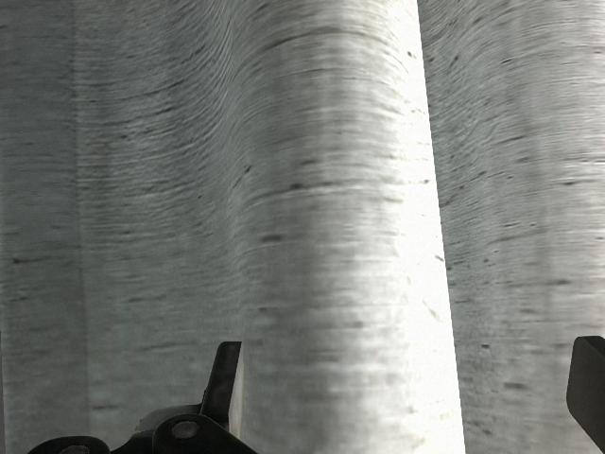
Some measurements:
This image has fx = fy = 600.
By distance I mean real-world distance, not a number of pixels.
The direct distance between point (x=214, y=82) and point (x=538, y=43) works out to 15.2 centimetres.
Point (x=12, y=113) is at a depth of 28.8 centimetres.
The camera sees point (x=502, y=434) at a depth of 28.0 centimetres.
The range from the camera to point (x=214, y=82) is 24.4 centimetres.
The camera sees point (x=538, y=43) at a depth of 28.0 centimetres.
Comparing point (x=319, y=426) and point (x=208, y=102), the more distant object is point (x=208, y=102).
